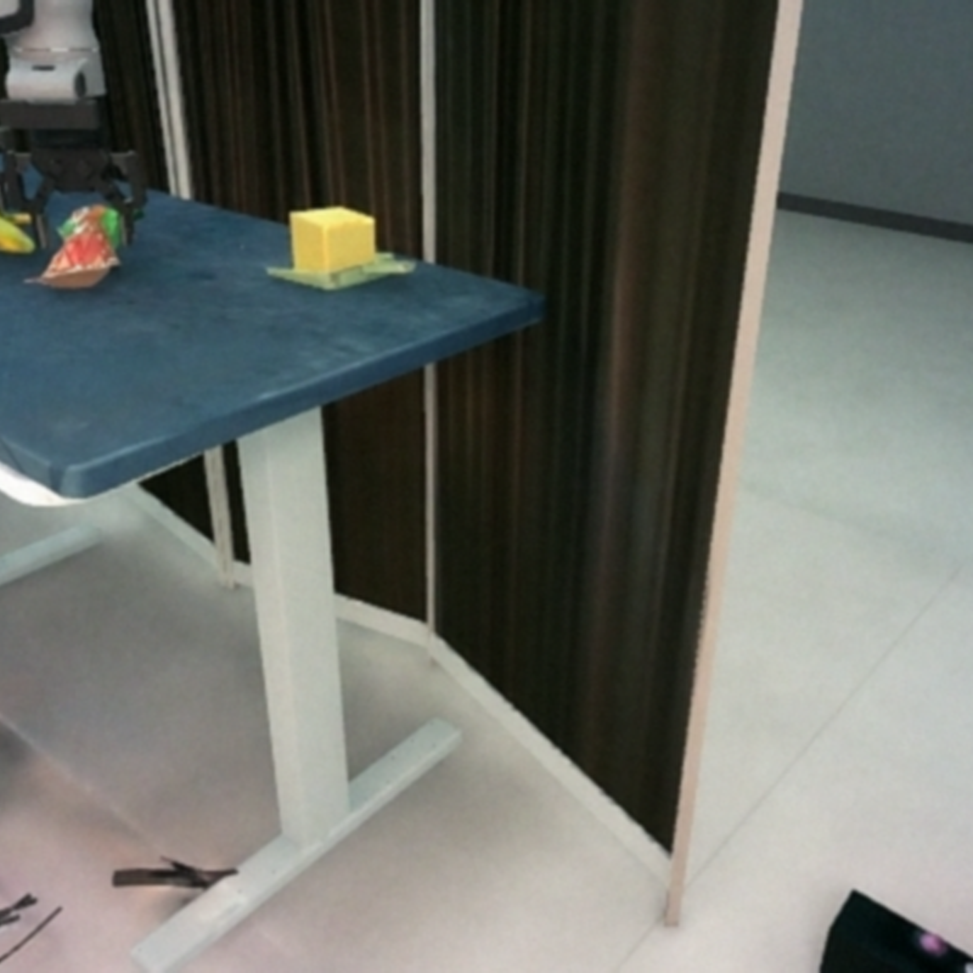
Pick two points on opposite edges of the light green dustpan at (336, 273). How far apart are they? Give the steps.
Real size ≈ 14.7 cm
Endpoints: (294, 279), (415, 263)
Apparent size = √((415 − 294)² + (279 − 263)²) = 122 px
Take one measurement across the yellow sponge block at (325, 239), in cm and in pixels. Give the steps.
Real size ≈ 9.7 cm
Endpoints: (292, 242), (374, 236)
Apparent size = √((374 − 292)² + (242 − 236)²) = 82 px
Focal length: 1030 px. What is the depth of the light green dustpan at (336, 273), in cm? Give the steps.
Distance from the camera = focal length × real size / apparent size = 1030 × 14.7 / 122 = 124.1 cm
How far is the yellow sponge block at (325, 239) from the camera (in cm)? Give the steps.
Distance from the camera = focal length × real size / apparent size = 1030 × 9.7 / 82 = 121.8 cm
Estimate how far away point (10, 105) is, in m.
1.04
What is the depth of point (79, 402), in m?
0.88
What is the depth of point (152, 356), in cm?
98.5
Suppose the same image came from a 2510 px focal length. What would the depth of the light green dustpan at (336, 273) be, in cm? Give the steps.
Distance from the camera = focal length × real size / apparent size = 2510 × 14.7 / 122 = 302.4 cm
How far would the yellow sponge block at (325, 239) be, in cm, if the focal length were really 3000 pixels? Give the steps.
Distance from the camera = focal length × real size / apparent size = 3000 × 9.7 / 82 = 354.9 cm
